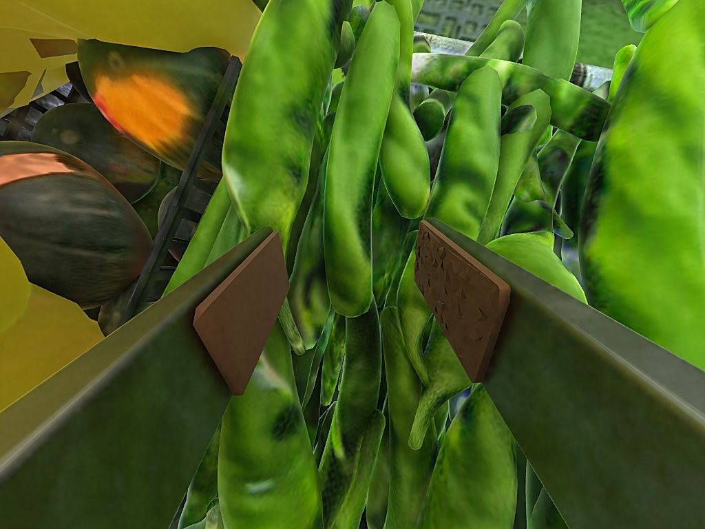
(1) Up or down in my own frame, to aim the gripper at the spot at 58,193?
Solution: up
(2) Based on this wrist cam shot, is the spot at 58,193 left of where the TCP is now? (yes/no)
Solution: yes
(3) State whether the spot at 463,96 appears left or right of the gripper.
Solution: right
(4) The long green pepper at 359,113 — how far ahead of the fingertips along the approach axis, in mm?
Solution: 35 millimeters
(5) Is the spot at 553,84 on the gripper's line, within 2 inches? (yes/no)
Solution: no
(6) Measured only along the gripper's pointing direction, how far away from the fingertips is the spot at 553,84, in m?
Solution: 0.060 meters
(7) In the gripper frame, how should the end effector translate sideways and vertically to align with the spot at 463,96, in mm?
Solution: 63 millimeters right, 66 millimeters up
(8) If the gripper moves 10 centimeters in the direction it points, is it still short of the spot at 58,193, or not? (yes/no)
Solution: no
